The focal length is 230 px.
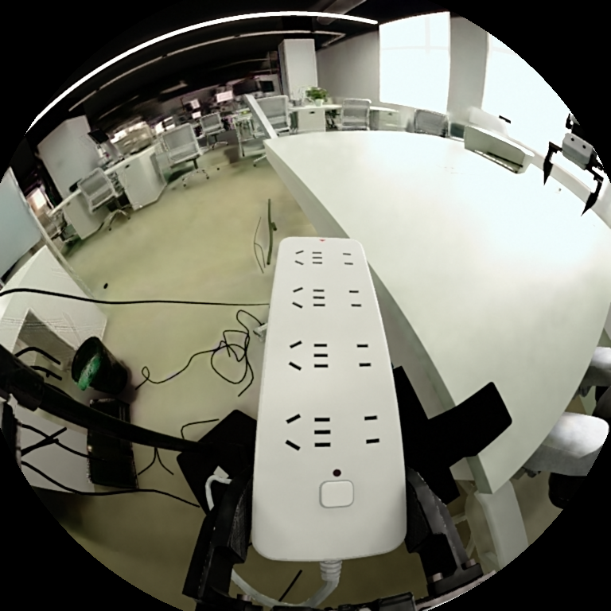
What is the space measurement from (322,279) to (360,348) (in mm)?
55

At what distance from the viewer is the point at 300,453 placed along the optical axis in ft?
0.277

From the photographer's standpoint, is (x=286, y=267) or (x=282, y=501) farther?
(x=286, y=267)

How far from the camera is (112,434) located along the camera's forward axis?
250 mm

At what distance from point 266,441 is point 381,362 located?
7.0cm

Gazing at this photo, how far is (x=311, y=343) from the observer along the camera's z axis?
120 millimetres

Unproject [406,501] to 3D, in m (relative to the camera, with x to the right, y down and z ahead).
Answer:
(0.045, 0.088, 0.067)

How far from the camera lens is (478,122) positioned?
0.697 m

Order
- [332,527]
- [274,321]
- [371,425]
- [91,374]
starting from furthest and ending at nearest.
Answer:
[91,374] > [274,321] > [371,425] > [332,527]

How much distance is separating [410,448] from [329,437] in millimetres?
105

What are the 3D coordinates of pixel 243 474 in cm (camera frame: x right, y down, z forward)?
(-3.0, 8.1, 8.5)

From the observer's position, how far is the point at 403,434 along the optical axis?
15.0 centimetres

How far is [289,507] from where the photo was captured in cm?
6.8

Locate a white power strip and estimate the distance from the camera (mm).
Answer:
(313,371), 110 mm

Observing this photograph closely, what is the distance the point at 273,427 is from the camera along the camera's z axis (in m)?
0.092

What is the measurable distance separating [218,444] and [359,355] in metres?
0.720

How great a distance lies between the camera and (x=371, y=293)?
0.144 m

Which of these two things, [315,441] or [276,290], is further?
[276,290]

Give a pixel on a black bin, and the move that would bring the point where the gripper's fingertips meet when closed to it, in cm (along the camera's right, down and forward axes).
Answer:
(102, 367), offset (-90.7, 19.1, 59.2)
